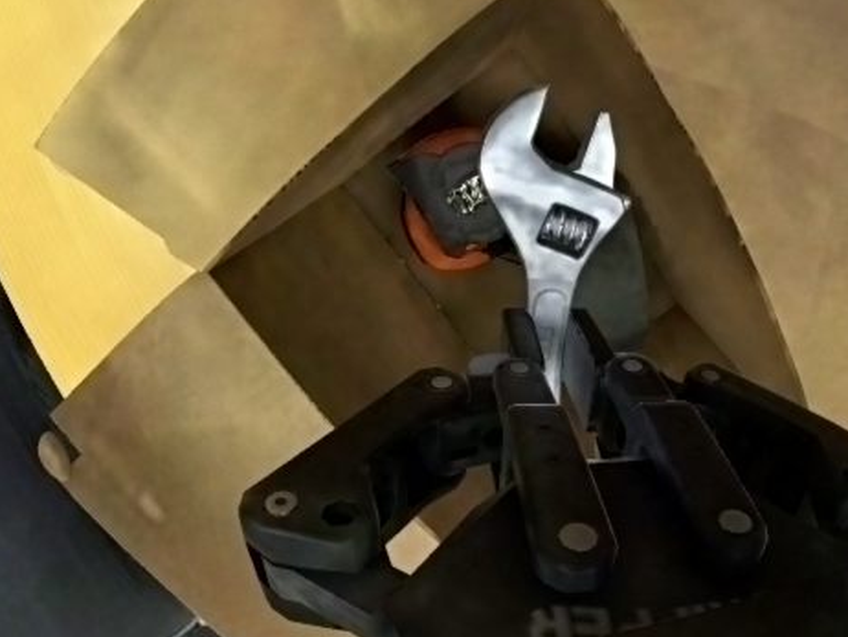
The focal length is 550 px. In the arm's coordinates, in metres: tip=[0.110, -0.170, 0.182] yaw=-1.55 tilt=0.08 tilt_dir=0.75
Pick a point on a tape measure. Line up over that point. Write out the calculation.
Tape measure: at (452, 215)
Going straight down, the gripper lands at: (507, 227)
Error right in the picture ≈ -0.034 m
Error up in the picture ≈ 0.009 m
Picture right, in the arm's axes = (cos(yaw), sin(yaw)) = (cos(-1.55), sin(-1.55)) = (0.021, -1.000)
Picture up, in the arm's axes = (-sin(yaw), cos(yaw)) = (1.000, 0.021)
Move = error right × picture right + error up × picture up = -0.034 × (0.021, -1.000) + 0.009 × (1.000, 0.021) = (0.008, 0.034) m
Target = tip + move = (0.110, -0.170) + (0.008, 0.034) = (0.118, -0.136) m
Length of the move = √(0.008² + 0.034²) = 0.035 m
Already lined up (within 0.02 m)? 0.035 ≥ 0.02, so no
